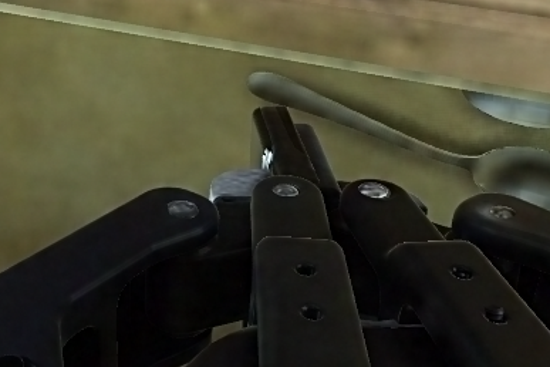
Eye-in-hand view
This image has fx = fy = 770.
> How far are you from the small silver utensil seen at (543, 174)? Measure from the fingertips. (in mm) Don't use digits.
one hundred ninety-one millimetres
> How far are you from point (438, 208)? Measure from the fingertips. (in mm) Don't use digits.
one hundred ninety-five millimetres
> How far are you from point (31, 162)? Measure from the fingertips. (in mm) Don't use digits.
two hundred forty-seven millimetres
